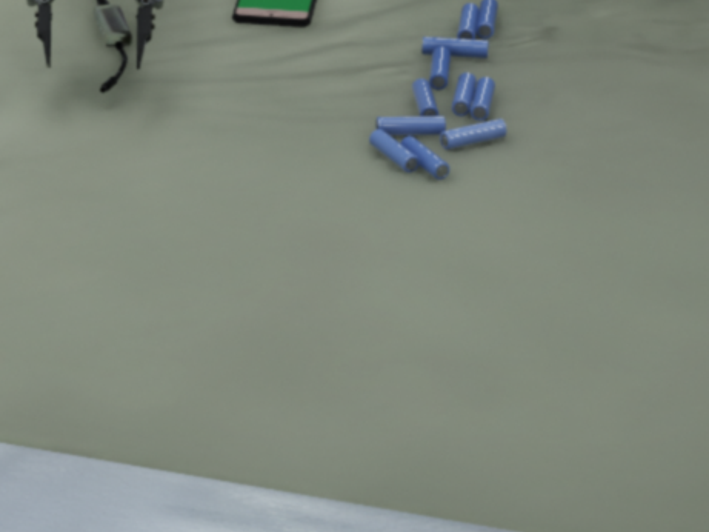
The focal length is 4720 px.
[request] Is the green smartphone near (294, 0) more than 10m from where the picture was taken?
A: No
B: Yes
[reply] A
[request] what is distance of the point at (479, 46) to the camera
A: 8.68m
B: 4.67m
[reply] B
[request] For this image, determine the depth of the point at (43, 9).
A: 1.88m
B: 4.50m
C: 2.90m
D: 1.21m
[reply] B
